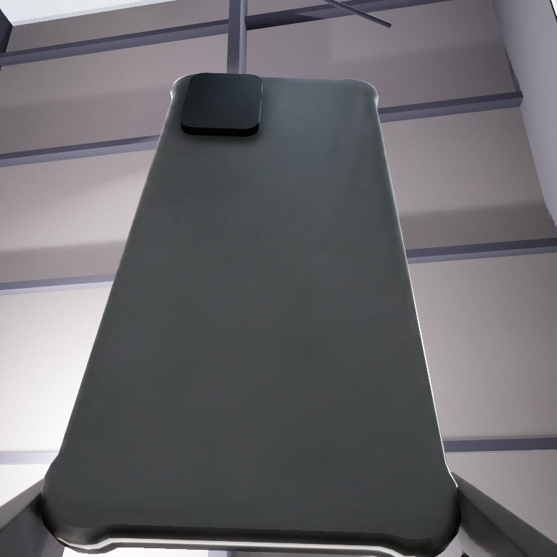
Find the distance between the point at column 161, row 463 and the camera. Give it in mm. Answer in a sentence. Seen from the camera, the point at column 161, row 463 lies at a depth of 94 millimeters.
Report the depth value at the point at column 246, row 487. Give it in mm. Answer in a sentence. The point at column 246, row 487 sits 91 millimeters from the camera.
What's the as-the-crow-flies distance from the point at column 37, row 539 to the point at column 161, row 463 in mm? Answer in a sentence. The straight-line distance between the point at column 37, row 539 and the point at column 161, row 463 is 24 millimeters.
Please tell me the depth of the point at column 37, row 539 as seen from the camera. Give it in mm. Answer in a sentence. In this image, the depth of the point at column 37, row 539 is roughly 88 millimeters.
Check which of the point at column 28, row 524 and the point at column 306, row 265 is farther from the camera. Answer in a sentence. Between the point at column 28, row 524 and the point at column 306, row 265, the more distant from the lens is the point at column 306, row 265.
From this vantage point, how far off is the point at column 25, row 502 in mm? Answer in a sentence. From the viewpoint of this photo, the point at column 25, row 502 is 86 millimeters away.
